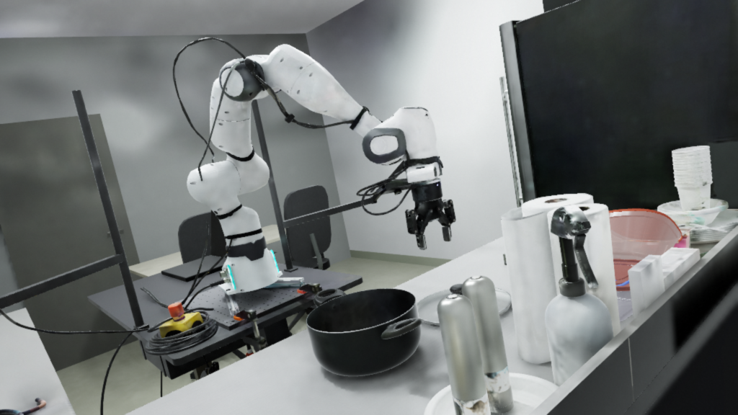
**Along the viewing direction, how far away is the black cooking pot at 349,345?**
Approximately 3.1 feet.

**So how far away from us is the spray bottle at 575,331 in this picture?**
Approximately 2.4 feet.

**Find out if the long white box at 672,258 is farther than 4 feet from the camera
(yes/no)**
No.

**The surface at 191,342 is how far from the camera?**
Approximately 4.0 feet.

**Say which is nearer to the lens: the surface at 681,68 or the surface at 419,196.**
The surface at 419,196.

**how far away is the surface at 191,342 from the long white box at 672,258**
Approximately 3.6 feet.

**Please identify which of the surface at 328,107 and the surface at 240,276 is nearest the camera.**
The surface at 328,107.

